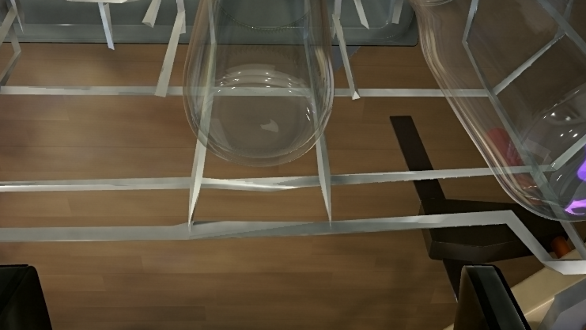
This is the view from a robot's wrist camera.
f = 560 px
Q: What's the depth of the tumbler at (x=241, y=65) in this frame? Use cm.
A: 22.8 centimetres
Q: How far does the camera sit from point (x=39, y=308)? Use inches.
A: 4.5 inches
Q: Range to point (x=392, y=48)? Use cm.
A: 99.9 centimetres
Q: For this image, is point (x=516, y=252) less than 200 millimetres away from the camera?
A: no
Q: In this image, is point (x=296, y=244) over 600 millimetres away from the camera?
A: yes
